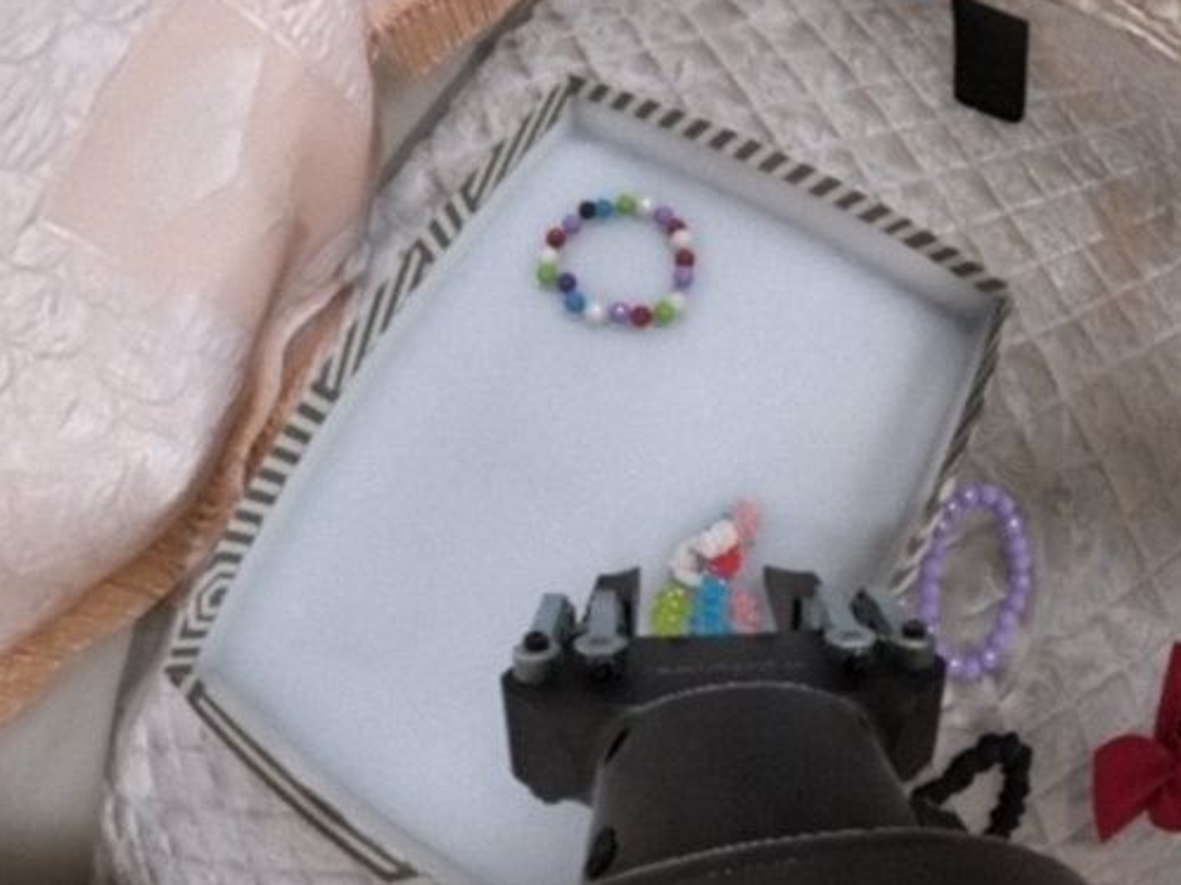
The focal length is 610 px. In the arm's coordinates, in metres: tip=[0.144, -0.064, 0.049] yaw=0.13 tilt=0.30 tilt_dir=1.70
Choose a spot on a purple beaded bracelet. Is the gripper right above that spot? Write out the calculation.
Purple beaded bracelet: at (966, 499)
Going straight down, the gripper lands at: (701, 572)
Offset right in the image ≈ 0.113 m
Offset up in the image ≈ 0.023 m
Image right, in the arm's axes = (cos(yaw), sin(yaw)) = (cos(0.13), sin(0.13)) = (0.992, 0.130)
Image up, in the arm's axes = (-sin(yaw), cos(yaw)) = (-0.130, 0.992)
Move = offset right × image right + offset up × image up = 0.113 × (0.992, 0.130) + 0.023 × (-0.130, 0.992) = (0.109, 0.038) m
Goal = tip + move = (0.144, -0.064) + (0.109, 0.038) = (0.253, -0.026) m
Distance to move = √(0.109² + 0.038²) = 0.115 m
Lined up (within 0.02 m)? 0.115 ≥ 0.02, so no
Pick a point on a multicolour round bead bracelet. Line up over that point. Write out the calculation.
Multicolour round bead bracelet: at (684, 252)
Going straight down, the gripper lands at: (701, 572)
Offset right in the image ≈ -0.005 m
Offset up in the image ≈ 0.135 m
Image right, in the arm's axes = (cos(yaw), sin(yaw)) = (cos(0.13), sin(0.13)) = (0.992, 0.130)
Image up, in the arm's axes = (-sin(yaw), cos(yaw)) = (-0.130, 0.992)
Move = offset right × image right + offset up × image up = -0.005 × (0.992, 0.130) + 0.135 × (-0.130, 0.992) = (-0.023, 0.133) m
Goal = tip + move = (0.144, -0.064) + (-0.023, 0.133) = (0.121, 0.069) m
Distance to move = √((-0.023)² + 0.133²) = 0.135 m
Lined up before moving (within 0.02 m)? 0.135 ≥ 0.02, so no
